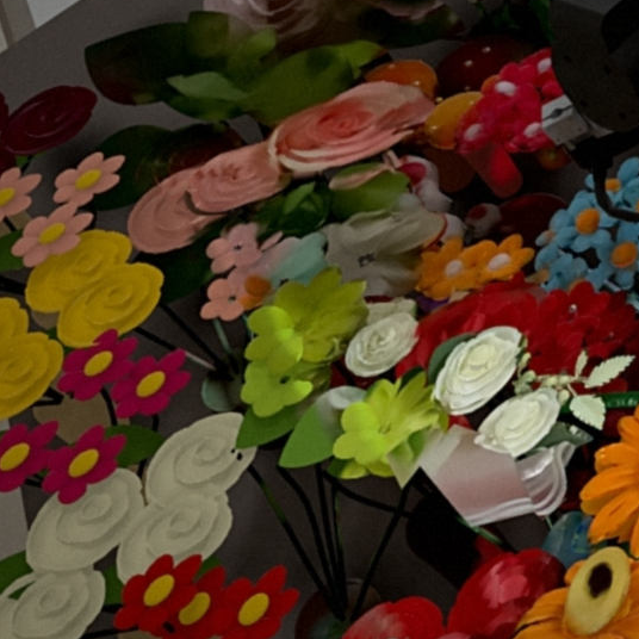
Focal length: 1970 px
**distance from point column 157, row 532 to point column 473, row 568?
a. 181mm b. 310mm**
a

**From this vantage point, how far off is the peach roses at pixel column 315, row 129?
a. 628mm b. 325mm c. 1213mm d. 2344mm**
c

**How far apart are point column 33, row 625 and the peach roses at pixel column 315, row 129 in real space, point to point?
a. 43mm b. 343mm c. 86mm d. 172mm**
b

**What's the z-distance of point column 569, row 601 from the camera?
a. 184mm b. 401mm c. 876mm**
c

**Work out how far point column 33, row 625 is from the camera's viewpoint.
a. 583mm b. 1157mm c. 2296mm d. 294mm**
b

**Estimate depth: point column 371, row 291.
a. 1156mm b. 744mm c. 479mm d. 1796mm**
a

